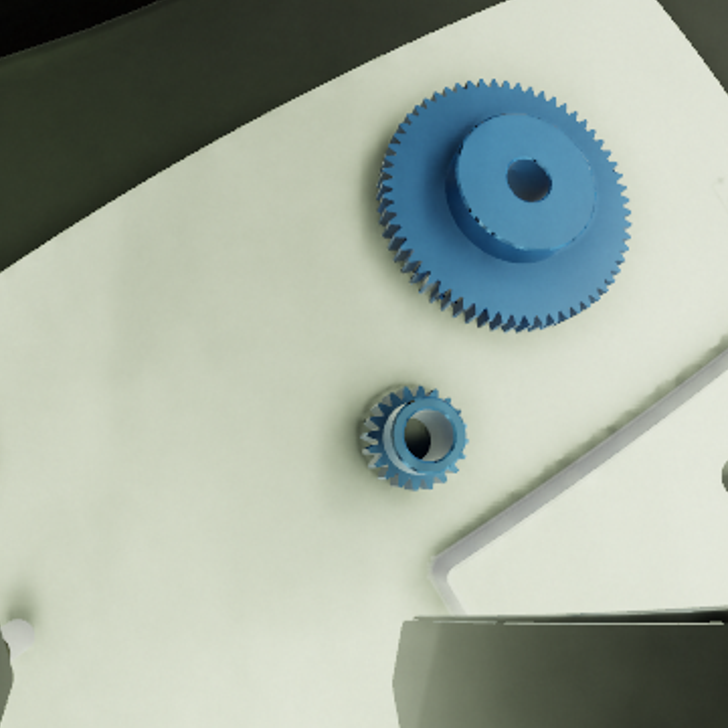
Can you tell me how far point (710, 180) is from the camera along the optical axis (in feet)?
0.631

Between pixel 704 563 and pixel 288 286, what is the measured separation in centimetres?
11.8

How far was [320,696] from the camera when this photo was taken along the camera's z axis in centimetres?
15.7

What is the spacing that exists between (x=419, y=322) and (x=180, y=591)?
0.269 feet

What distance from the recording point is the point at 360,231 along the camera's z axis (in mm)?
175

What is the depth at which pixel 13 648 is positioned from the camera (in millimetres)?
134

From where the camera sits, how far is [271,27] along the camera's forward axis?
0.179m

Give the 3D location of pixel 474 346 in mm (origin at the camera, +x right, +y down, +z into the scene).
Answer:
(26, -4, 175)

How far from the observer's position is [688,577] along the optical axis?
0.525ft

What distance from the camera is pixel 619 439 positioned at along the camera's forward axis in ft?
0.562

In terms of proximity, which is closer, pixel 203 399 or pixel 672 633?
pixel 672 633

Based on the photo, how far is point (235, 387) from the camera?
165 mm

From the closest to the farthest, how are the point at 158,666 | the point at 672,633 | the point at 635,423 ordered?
the point at 672,633, the point at 158,666, the point at 635,423

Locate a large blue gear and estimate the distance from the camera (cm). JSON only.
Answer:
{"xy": [540, 253], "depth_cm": 16.2}

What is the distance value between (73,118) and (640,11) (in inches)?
6.42

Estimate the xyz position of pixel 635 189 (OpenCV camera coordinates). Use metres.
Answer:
(0.073, -0.047, 0.188)

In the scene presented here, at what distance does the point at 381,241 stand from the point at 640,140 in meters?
0.081

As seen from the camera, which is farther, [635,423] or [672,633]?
[635,423]
